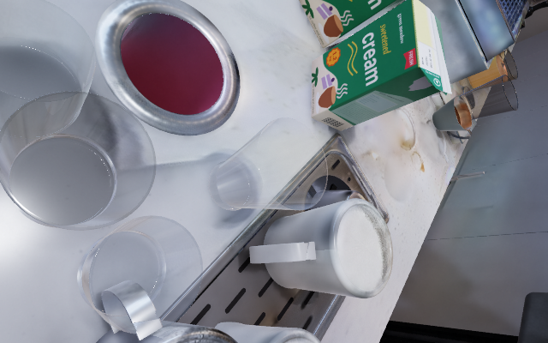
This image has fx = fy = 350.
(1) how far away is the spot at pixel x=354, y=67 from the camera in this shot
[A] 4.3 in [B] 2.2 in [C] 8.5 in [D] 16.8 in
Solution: D
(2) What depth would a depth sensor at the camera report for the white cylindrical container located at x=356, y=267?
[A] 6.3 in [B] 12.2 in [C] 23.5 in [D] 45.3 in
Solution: B
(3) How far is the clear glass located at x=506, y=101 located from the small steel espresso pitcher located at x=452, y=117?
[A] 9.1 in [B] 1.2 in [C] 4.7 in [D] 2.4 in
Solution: C
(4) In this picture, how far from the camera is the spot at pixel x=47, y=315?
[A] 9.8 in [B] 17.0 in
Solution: A
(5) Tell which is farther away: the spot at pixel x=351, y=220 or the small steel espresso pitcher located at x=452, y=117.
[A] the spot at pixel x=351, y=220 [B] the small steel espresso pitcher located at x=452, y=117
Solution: B
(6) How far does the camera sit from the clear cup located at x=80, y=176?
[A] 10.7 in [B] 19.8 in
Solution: A
